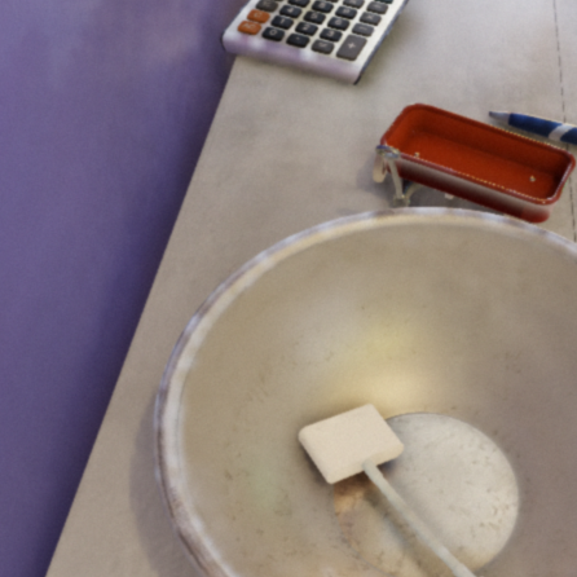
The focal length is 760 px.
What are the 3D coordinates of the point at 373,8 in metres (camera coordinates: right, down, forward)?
(0.062, -0.194, 0.553)

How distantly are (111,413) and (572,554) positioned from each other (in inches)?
8.32

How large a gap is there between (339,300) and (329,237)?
0.109ft

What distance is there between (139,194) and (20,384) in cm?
15.3

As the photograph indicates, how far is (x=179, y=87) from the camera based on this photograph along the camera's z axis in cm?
50.0

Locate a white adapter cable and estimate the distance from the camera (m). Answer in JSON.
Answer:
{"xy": [338, 440], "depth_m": 0.321}

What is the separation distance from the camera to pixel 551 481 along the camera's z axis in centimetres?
30.9

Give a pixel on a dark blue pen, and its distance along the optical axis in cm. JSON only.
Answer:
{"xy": [558, 132], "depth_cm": 46.7}

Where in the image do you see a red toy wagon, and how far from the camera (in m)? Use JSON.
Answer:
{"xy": [518, 171], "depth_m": 0.420}

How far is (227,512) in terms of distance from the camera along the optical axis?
0.284m

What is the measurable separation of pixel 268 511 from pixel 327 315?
0.090 m

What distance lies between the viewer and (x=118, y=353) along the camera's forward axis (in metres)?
0.413

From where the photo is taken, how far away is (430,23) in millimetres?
570

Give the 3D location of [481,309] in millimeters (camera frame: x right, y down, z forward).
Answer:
(89, 10, 341)

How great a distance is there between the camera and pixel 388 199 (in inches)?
17.59

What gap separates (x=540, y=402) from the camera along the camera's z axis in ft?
1.076

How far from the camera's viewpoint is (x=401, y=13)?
1.906 ft
